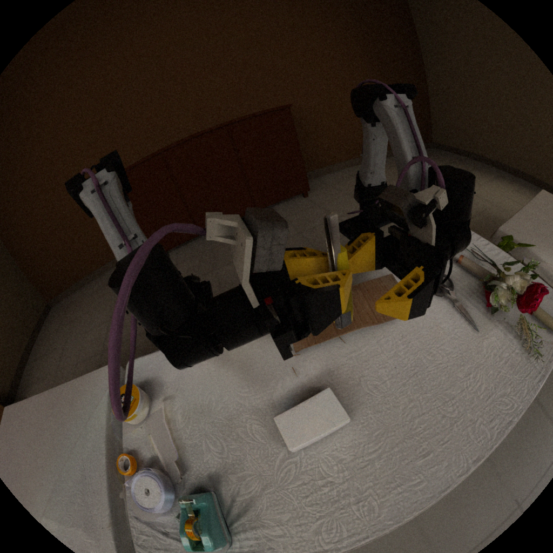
closer: pixel (372, 133) or the white roll at (145, 483) ... The white roll at (145, 483).
closer: the beige roll at (481, 271) or pixel (316, 436) ... Pixel (316, 436).
closer: the white block at (324, 417) or the yellow utility knife at (333, 248) ... The yellow utility knife.
closer: the scissors at (452, 298) or the teal tape dispenser at (204, 528) ... The teal tape dispenser.
closer: pixel (314, 290) or pixel (326, 435) ... Pixel (314, 290).
closer: pixel (444, 178) or pixel (361, 283) ... Pixel (444, 178).
